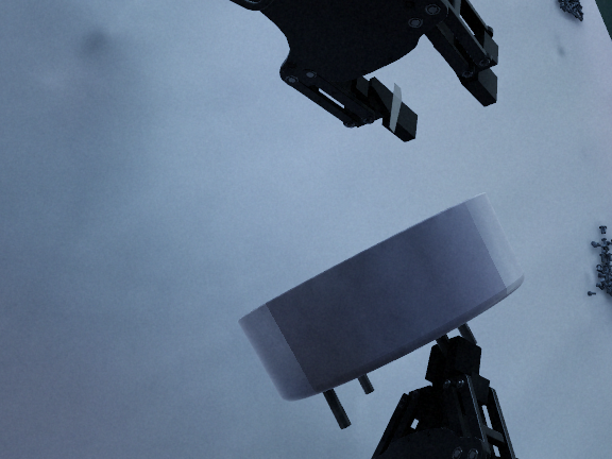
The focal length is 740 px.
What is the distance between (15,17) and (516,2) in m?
0.577

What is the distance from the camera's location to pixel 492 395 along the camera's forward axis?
0.339 meters

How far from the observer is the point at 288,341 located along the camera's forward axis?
36.3cm

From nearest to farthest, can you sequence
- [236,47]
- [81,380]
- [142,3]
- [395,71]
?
[81,380] → [142,3] → [236,47] → [395,71]

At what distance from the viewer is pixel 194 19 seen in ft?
1.780

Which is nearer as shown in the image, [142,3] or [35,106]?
[35,106]

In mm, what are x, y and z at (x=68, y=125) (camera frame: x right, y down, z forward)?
(-149, -65, 460)

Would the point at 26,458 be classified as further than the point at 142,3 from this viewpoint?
No

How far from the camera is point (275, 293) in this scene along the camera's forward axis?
20.86 inches

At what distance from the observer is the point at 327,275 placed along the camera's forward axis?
13.61 inches

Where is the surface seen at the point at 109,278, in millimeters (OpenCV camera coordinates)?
(-121, 31, 454)

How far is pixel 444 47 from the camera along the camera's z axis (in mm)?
323

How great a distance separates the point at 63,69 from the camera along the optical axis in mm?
467

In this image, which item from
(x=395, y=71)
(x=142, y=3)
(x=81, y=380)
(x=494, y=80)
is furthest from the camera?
(x=395, y=71)

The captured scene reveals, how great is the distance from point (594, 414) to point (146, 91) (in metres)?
0.540

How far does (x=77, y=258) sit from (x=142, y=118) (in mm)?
110

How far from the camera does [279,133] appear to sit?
0.568 metres

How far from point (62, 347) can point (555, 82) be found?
64.2cm

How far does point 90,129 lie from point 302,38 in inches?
7.82

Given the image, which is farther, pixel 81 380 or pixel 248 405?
pixel 248 405

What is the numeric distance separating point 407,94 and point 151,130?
0.892 feet

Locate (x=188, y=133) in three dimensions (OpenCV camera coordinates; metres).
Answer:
(-0.082, -0.067, 0.516)

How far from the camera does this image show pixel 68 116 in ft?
1.515
